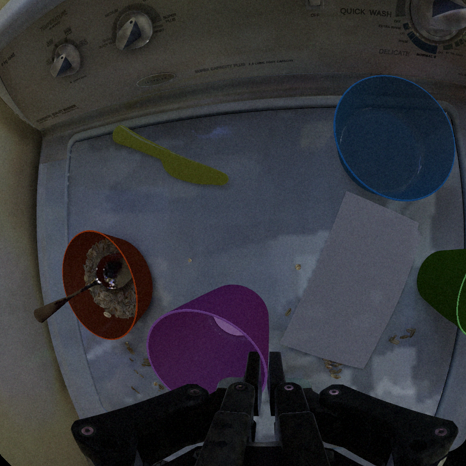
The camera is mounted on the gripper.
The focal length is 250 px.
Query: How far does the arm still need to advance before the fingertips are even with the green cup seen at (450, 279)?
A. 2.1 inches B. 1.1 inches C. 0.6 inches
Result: B
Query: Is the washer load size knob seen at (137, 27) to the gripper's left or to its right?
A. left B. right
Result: A
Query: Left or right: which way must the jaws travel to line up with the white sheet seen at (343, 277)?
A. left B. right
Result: B
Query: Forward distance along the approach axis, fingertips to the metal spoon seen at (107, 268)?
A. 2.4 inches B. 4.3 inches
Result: B
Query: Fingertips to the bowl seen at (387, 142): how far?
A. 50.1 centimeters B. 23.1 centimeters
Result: B
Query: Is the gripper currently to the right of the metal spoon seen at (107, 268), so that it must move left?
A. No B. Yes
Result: B
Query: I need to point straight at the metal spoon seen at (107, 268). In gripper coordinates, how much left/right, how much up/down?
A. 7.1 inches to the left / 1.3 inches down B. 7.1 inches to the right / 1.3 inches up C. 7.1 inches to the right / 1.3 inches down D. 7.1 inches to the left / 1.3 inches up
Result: D
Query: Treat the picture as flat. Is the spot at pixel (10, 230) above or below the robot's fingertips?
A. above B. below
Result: A
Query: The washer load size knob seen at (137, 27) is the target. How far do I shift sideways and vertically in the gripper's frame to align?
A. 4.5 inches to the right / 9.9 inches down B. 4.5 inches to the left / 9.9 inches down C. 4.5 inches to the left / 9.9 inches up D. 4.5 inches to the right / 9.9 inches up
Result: C
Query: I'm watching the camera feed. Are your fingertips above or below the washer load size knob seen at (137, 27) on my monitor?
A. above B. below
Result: B
